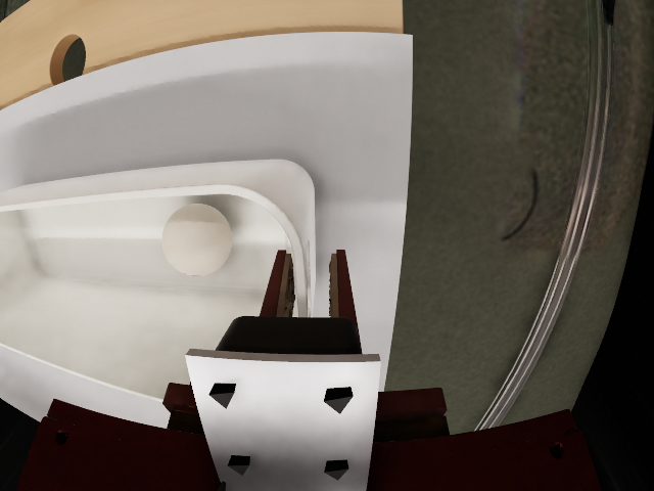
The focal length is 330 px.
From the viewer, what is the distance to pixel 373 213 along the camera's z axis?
0.181m

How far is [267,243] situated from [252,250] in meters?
0.010

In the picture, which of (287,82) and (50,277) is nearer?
(287,82)

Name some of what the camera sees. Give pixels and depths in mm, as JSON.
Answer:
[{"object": "white ping pong ball", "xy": [201, 226], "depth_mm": 154}]

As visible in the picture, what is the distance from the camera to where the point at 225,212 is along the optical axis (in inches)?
7.27

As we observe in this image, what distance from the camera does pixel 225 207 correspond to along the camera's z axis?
183 millimetres

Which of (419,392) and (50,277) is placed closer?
(419,392)

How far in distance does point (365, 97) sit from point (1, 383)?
2.437 feet

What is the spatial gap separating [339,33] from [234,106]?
0.069 m

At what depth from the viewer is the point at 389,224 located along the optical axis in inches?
7.21

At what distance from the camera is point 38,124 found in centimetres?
16.9

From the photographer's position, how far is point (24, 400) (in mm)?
354

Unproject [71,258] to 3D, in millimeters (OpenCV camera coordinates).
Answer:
(-210, 10, 210)

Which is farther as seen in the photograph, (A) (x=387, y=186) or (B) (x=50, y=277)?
(B) (x=50, y=277)

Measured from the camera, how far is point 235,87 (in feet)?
0.519

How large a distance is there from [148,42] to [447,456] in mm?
255

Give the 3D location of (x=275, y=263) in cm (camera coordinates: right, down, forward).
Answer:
(-2.0, 0.7, 12.4)

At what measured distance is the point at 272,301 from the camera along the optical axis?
10.8 cm
